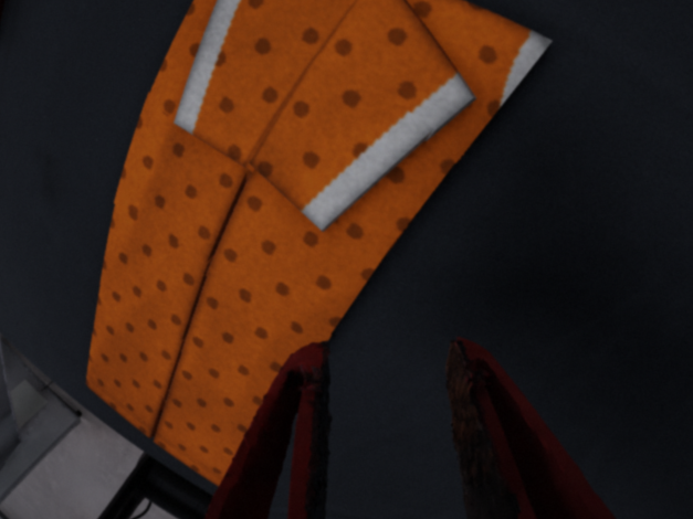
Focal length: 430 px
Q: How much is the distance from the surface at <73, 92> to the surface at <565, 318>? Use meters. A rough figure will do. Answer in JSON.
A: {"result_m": 0.35}
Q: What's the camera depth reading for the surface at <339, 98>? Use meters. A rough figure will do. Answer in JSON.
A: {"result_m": 0.19}
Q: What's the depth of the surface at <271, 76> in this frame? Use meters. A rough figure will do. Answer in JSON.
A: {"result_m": 0.20}
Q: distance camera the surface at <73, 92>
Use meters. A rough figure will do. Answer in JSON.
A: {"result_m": 0.25}
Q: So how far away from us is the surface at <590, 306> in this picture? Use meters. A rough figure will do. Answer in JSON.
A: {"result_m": 0.20}
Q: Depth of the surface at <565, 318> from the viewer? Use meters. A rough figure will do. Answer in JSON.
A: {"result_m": 0.21}
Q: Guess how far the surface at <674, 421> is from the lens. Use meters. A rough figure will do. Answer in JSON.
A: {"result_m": 0.21}
